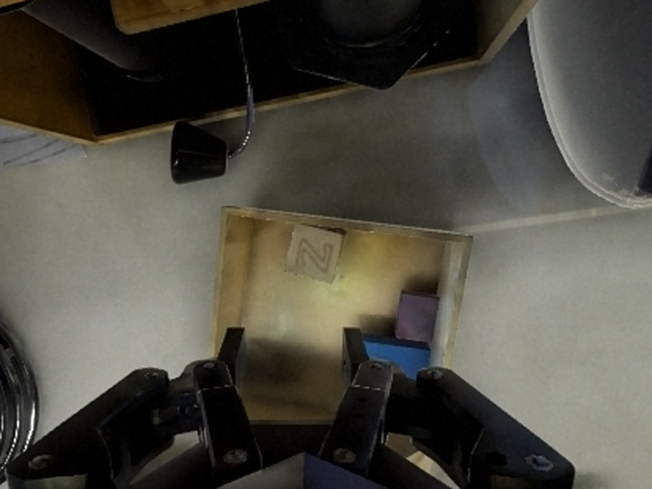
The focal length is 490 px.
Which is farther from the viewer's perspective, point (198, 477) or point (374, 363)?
point (374, 363)

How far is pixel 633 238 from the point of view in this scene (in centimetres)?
30.6

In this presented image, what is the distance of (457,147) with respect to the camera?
31.1 centimetres

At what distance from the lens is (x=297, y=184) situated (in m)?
0.321

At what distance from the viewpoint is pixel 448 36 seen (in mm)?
294

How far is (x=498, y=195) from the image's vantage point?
0.311 metres

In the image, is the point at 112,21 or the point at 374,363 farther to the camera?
the point at 112,21

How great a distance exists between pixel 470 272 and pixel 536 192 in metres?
0.061

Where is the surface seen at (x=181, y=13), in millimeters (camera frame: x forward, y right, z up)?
(165, -47, 74)

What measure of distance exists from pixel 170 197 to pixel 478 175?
19.7 cm

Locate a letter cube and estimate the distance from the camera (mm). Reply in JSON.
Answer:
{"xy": [319, 244], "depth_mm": 287}

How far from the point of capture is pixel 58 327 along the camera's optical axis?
341mm

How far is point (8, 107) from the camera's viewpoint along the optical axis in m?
0.242

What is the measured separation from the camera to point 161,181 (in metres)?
0.328

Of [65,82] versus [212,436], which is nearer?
[212,436]

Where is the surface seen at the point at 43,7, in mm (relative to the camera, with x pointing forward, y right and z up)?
(194, -110, 91)

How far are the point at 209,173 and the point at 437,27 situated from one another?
0.148 m

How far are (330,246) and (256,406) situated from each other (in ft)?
0.390
